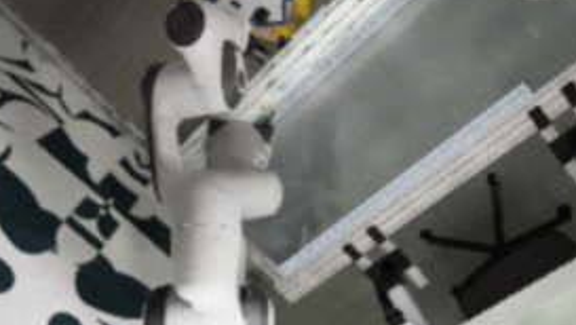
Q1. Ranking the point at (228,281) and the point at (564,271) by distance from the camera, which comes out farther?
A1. point at (228,281)

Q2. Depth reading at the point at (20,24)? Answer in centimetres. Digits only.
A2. 134.7

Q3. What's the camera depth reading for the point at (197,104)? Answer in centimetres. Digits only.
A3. 83.7

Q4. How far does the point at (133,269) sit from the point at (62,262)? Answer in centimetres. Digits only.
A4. 18.8

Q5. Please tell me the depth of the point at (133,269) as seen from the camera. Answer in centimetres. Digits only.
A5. 106.1

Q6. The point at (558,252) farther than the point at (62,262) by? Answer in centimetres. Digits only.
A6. 93.3

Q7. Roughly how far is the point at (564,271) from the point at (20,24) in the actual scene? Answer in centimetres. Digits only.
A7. 139.2

